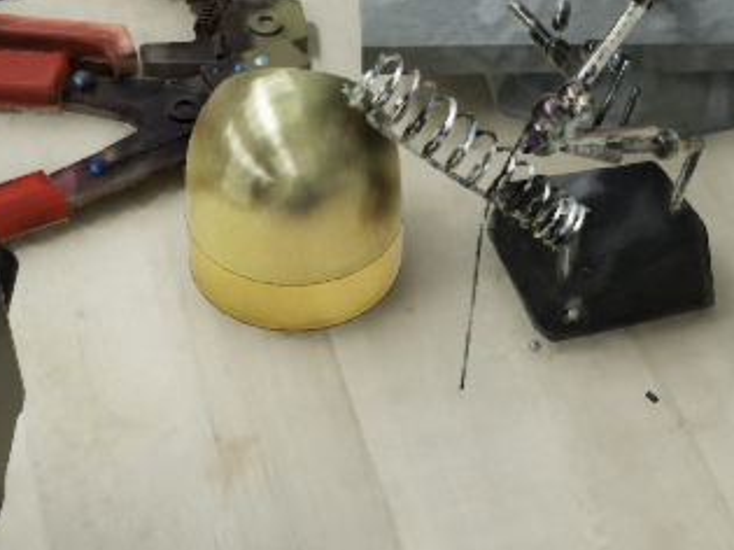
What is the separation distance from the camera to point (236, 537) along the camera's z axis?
1.728 ft

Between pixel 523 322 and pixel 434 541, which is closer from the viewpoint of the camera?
pixel 434 541

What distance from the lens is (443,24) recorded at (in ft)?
2.055

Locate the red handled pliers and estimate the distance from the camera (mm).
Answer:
(3, 201), 602 mm

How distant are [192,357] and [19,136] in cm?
11.7

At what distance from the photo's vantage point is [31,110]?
0.651m

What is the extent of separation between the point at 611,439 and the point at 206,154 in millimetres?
143

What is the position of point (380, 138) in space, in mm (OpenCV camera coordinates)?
(4, -40, 559)

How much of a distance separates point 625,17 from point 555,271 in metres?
0.108

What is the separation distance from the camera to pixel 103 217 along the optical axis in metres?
0.615

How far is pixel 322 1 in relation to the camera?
69.6 centimetres

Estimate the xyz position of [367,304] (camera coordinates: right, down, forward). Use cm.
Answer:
(0.0, 0.9, 58.4)

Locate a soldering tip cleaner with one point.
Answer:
(262, 236)

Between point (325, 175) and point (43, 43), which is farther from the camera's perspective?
point (43, 43)

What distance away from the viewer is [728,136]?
0.647m

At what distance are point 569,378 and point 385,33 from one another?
0.133 meters

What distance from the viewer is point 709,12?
2.076 ft

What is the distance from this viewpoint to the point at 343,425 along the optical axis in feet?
1.821

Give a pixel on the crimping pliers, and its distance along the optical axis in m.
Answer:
(259, 12), 0.674 m

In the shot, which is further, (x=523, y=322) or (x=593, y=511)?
(x=523, y=322)
